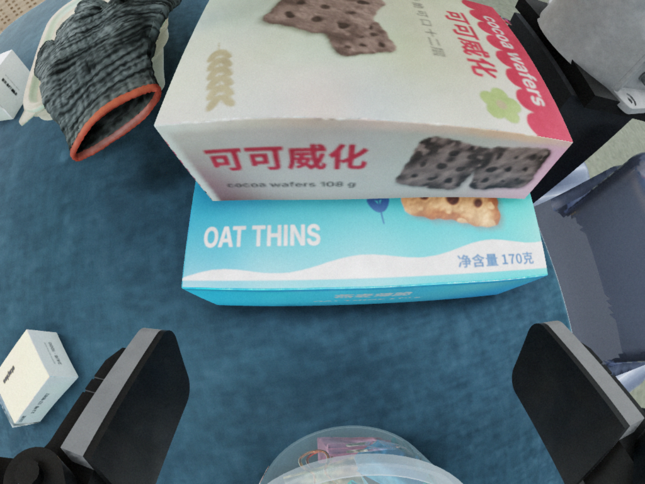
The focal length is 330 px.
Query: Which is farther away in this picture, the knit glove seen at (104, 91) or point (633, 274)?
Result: point (633, 274)
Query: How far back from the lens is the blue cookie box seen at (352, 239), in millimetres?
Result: 129 mm
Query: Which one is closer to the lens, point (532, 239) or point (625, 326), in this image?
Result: point (532, 239)
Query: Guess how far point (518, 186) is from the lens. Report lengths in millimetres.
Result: 124 mm
